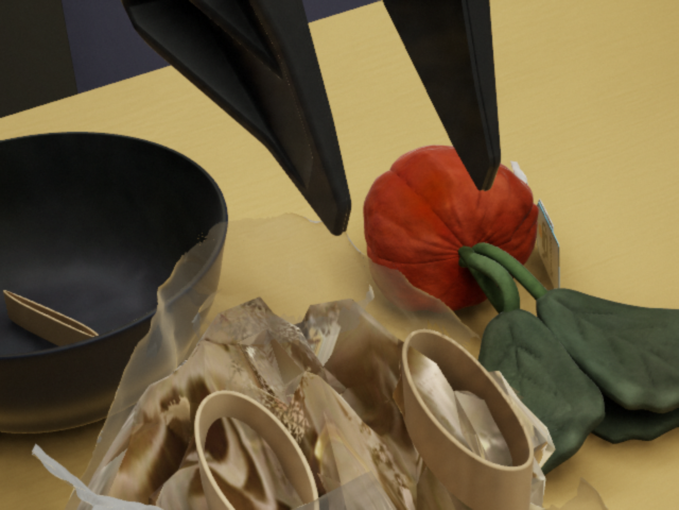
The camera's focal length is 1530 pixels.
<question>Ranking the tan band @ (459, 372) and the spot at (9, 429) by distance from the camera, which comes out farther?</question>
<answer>Farther: the spot at (9, 429)</answer>
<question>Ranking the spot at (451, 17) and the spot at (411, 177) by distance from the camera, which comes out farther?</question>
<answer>Farther: the spot at (411, 177)</answer>
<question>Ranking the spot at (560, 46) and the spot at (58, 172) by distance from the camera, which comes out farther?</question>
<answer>Farther: the spot at (560, 46)</answer>
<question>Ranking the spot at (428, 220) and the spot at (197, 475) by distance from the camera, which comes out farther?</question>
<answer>Farther: the spot at (428, 220)</answer>
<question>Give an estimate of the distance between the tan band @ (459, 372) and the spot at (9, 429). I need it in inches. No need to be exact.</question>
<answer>My estimate is 13 inches.</answer>
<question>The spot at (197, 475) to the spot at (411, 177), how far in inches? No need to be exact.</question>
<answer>Close to 14 inches.</answer>
